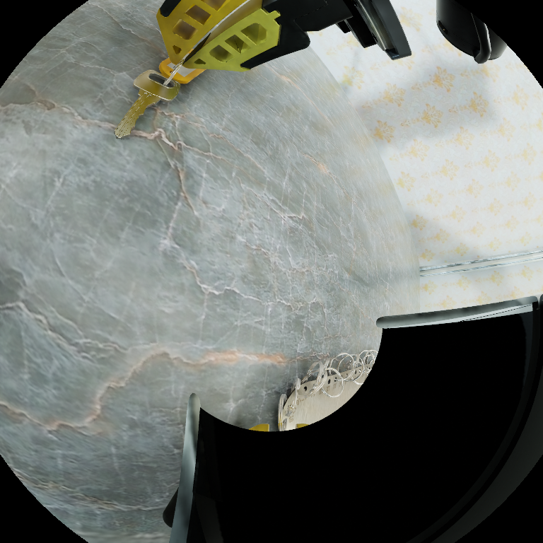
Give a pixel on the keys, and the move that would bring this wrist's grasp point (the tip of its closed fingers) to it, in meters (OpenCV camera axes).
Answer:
(167, 94), offset (-0.057, -0.167, -0.012)

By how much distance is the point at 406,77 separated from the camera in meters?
0.274

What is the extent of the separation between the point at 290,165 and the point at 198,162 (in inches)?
3.10

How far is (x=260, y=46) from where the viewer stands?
61 millimetres

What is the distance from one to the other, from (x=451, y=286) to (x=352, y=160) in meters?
0.599

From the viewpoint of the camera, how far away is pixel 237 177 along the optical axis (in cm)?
11.4

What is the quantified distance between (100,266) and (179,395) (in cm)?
5.8

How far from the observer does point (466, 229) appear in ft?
1.563

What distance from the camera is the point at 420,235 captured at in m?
0.573

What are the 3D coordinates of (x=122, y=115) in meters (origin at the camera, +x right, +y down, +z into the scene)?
(-0.066, -0.069, 0.068)

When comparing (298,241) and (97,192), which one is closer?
(97,192)

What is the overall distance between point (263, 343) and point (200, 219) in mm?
69

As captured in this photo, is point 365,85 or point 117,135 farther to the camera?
point 365,85

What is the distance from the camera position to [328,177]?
0.644ft

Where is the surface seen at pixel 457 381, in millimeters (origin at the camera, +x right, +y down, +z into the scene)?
(13, 8, 11)

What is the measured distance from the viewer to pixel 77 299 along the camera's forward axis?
0.055 metres

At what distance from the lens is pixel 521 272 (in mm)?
391

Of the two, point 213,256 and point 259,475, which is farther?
point 213,256
